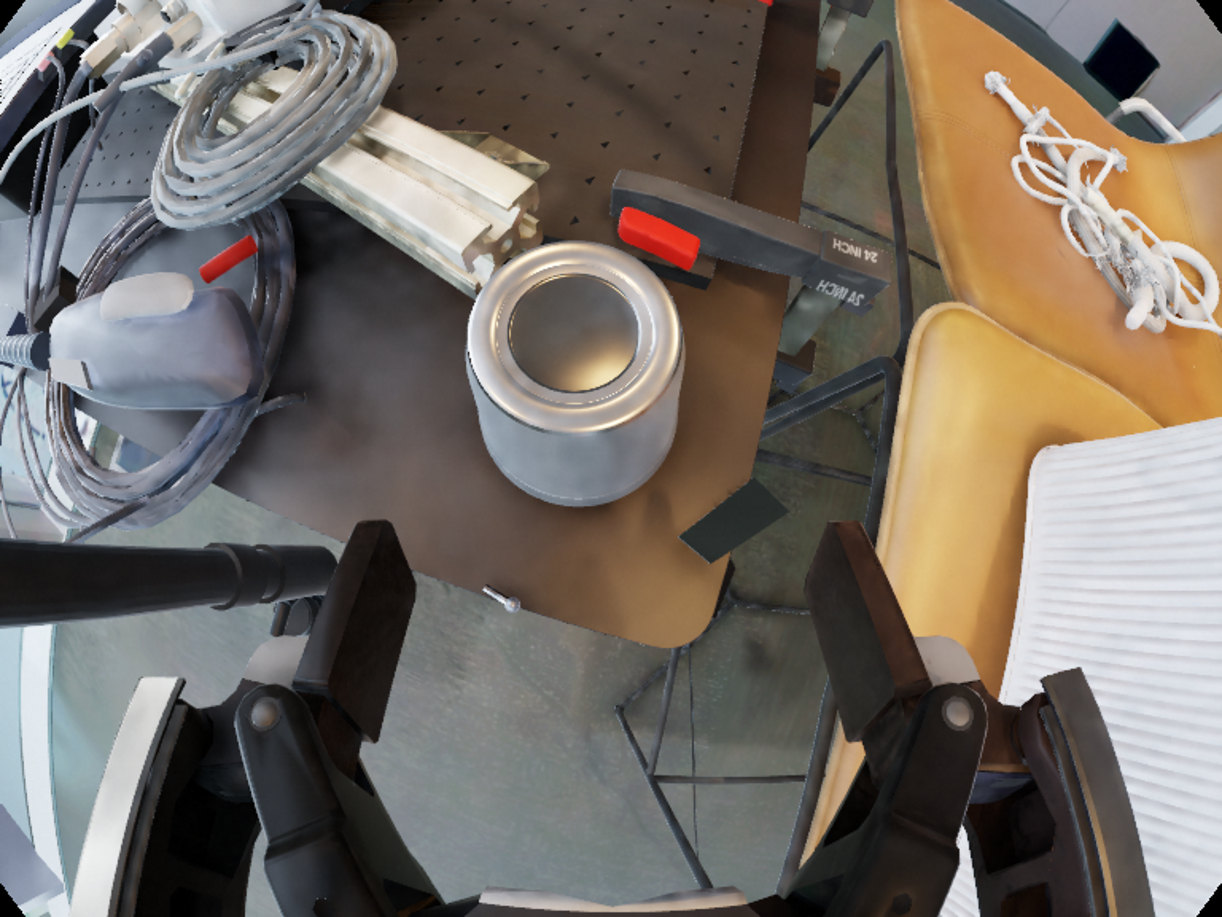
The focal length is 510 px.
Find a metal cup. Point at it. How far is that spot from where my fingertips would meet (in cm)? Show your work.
Where the fingertips would meet: pixel (612, 512), depth ≈ 10.6 cm
Metal cup: pixel (549, 351), depth ≈ 13.0 cm
Forward = object depth - fingertip depth = 13.0 - 10.6 = 2.4 cm
Right of the fingertips ≈ -1.6 cm
Down from the fingertips ≈ -3.9 cm
Distance = sqrt(forward^2 + right^2 + down^2) = sqrt(2.4^2 + (-1.6)^2 + (-3.9)^2) = 4.9 cm
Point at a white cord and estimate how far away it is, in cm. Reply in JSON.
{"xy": [1132, 273], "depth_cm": 24.3}
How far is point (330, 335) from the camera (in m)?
0.199
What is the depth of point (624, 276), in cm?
13.2
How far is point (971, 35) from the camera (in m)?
0.297
